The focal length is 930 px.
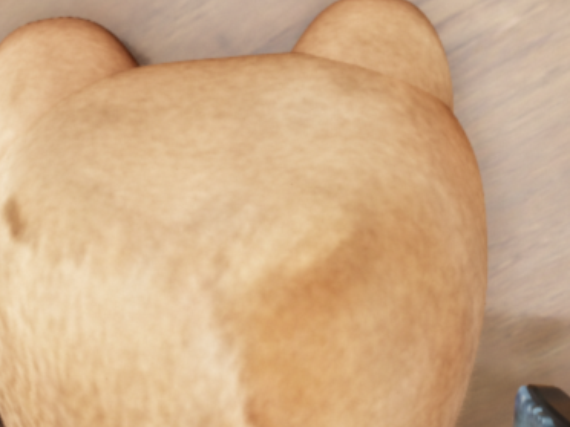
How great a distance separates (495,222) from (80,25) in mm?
97

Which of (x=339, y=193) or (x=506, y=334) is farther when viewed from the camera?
(x=506, y=334)

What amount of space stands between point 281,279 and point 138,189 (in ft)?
0.075

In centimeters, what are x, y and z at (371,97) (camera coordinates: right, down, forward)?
(1.3, -1.7, 13.7)

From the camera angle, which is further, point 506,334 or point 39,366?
point 506,334

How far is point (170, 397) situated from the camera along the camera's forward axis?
0.371 ft

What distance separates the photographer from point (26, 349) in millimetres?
118

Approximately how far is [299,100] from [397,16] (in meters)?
0.030

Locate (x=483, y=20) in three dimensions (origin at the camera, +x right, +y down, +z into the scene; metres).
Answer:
(0.035, -0.034, 0.169)

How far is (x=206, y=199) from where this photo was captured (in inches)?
4.75

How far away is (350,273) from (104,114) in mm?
43

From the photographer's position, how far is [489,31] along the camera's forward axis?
17.1 cm

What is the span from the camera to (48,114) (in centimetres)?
13.6

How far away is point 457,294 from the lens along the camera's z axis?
0.128 metres

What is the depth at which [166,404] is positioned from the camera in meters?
0.113

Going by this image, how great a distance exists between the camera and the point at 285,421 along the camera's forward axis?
0.375 ft

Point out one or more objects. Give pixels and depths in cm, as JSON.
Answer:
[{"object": "brown plush toy", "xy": [230, 293], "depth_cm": 11.4}]

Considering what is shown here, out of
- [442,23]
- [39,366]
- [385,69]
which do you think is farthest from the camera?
[442,23]
